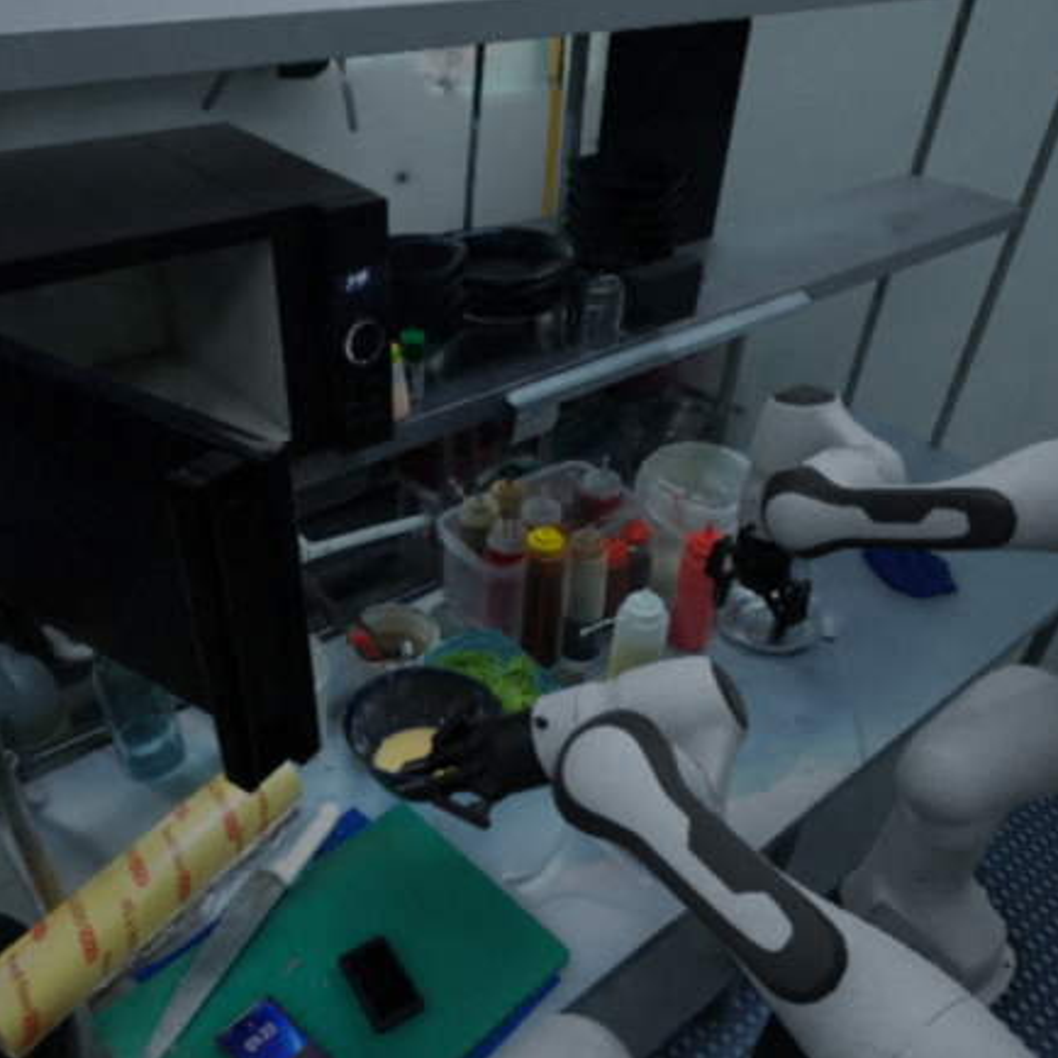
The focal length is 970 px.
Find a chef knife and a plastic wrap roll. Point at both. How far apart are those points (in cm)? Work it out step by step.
Chef knife: at (205, 966), depth ~ 116.4 cm
Plastic wrap roll: at (198, 876), depth ~ 121.4 cm
Difference across the image ~ 9.8 cm
Depth difference = 121.4 - 116.4 = 5.0 cm
Distance = sqrt(difference across the image**2 + depth difference**2) = sqrt(9.8**2 + 5.0**2) = 11.0 cm
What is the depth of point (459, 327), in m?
1.222
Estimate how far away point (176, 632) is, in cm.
69.9
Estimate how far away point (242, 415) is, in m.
1.047
